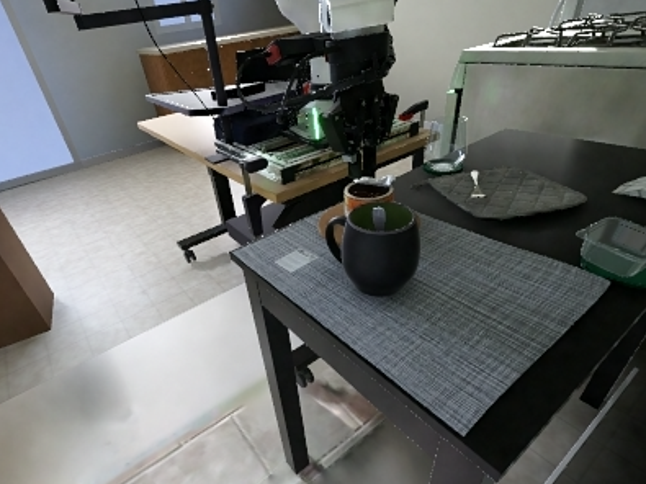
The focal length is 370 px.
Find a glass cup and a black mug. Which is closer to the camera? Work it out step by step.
Glass cup: at (447, 157), depth ~ 80.0 cm
Black mug: at (373, 272), depth ~ 47.0 cm
Comparison: 47.0 < 80.0
Closer: black mug
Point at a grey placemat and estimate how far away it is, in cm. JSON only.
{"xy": [457, 345], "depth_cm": 43.3}
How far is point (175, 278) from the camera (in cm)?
193.2
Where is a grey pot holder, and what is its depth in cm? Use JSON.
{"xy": [522, 197], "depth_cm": 68.0}
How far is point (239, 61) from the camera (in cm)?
121.6
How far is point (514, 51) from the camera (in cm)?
106.0
